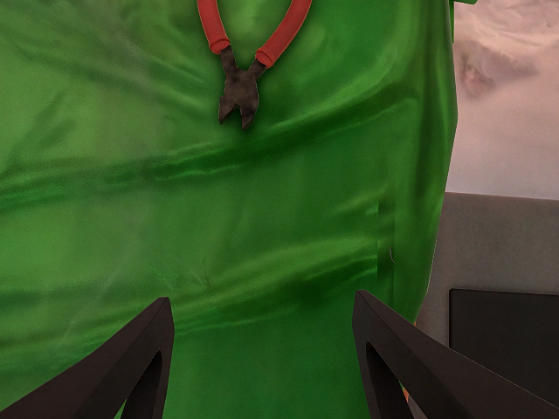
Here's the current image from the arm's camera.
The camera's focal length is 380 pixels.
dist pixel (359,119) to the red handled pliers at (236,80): 11 cm
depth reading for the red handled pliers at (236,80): 31 cm
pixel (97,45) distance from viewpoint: 32 cm
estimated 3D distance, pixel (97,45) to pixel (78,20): 3 cm
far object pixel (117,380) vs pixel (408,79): Pixel (408,79)
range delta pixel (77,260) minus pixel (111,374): 23 cm
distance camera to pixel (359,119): 32 cm
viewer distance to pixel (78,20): 32 cm
